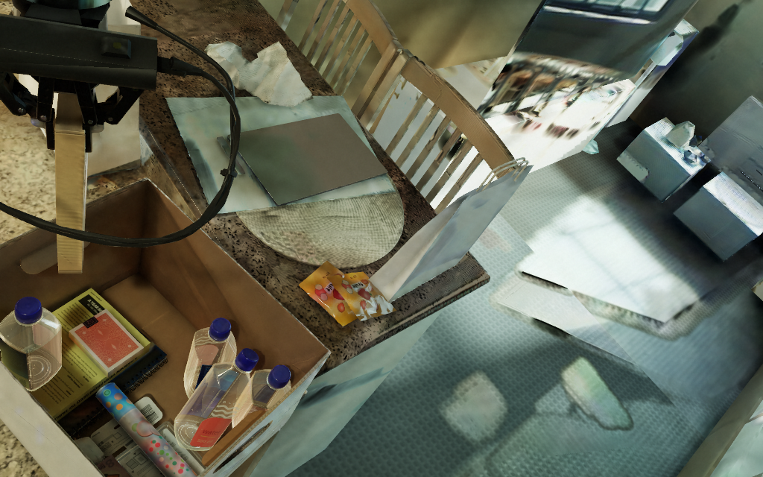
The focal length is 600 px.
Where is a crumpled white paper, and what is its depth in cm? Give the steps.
Location: (264, 83)
Edges: (239, 90), (286, 50)
Apparent span = sqrt((286 - 239)^2 + (90 - 50)^2) = 62 px
Real span ≈ 14.2 cm
Depth = focal length * real span / apparent span = 600 * 14.2 / 62 = 137.4 cm
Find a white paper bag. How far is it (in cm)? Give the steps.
Location: (444, 253)
Edges: (383, 295), (529, 165)
Apparent span = sqrt((529 - 383)^2 + (295 - 165)^2) = 195 px
Real span ≈ 35.2 cm
Depth = focal length * real span / apparent span = 600 * 35.2 / 195 = 108.3 cm
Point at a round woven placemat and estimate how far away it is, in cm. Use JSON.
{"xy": [331, 240], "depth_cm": 116.5}
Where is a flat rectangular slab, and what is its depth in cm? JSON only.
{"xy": [288, 151], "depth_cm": 125.4}
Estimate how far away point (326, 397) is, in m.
1.26
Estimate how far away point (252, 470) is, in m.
1.38
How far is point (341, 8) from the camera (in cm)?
219.0
